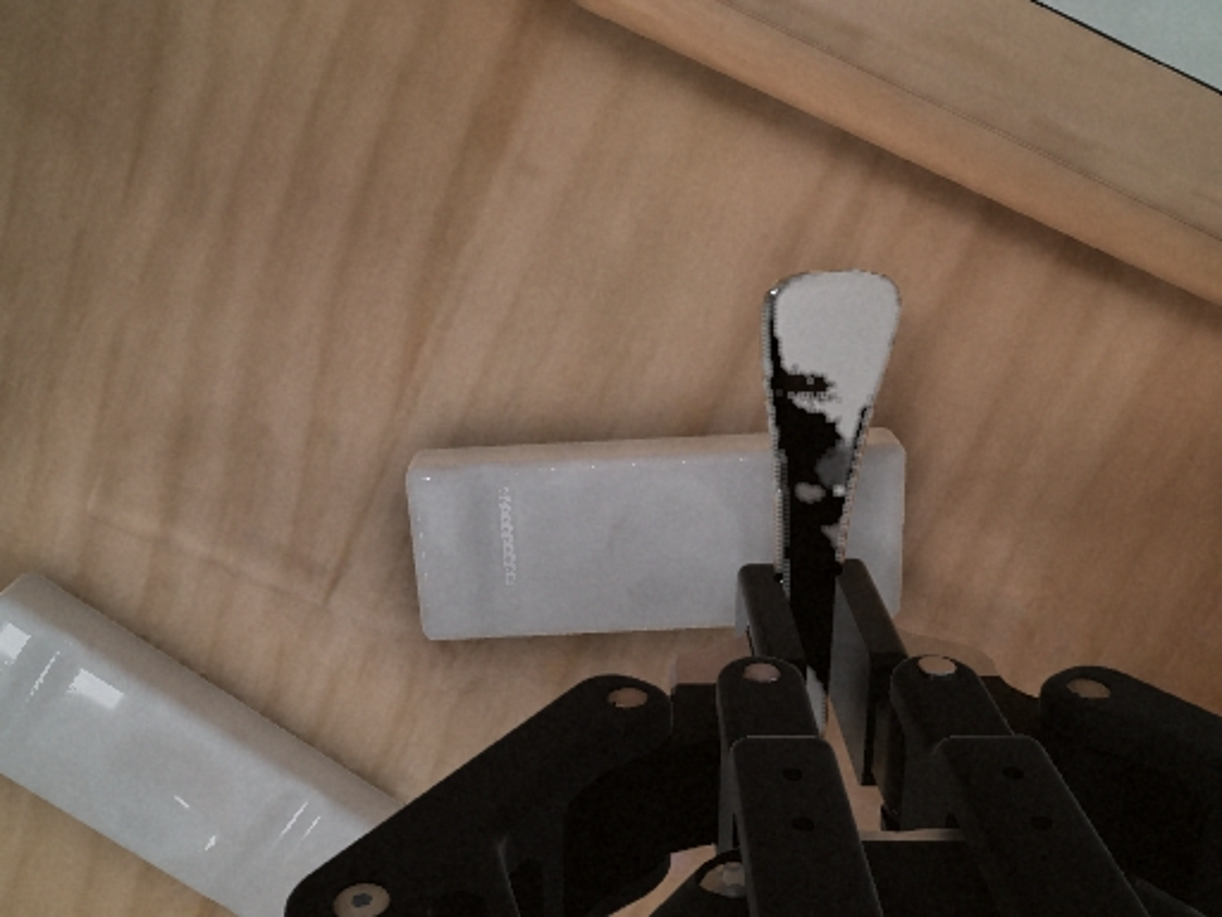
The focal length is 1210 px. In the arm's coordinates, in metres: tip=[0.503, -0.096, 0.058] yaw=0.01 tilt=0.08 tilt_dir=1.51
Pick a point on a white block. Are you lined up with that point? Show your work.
White block: pixel (509, 548)
Spot straight below the gripper: (770, 551)
Gap right in the picture ≈ -0.052 m
Gap up in the picture ≈ 0.002 m
Picture right, in the arm's axes = (cos(yaw), sin(yaw)) = (cos(0.01), sin(0.01)) = (1.000, 0.010)
Picture up, in the arm's axes = (-sin(yaw), cos(yaw)) = (-0.010, 1.000)
Move = gap right × picture right + gap up × picture up = -0.052 × (1.000, 0.010) + 0.002 × (-0.010, 1.000) = (-0.052, 0.001) m
New position = tip + move = (0.503, -0.096) + (-0.052, 0.001) = (0.451, -0.095) m
Distance to move = √((-0.052)² + 0.001²) = 0.052 m
Lined up (within 0.02 m)? 0.052 ≥ 0.02, so no
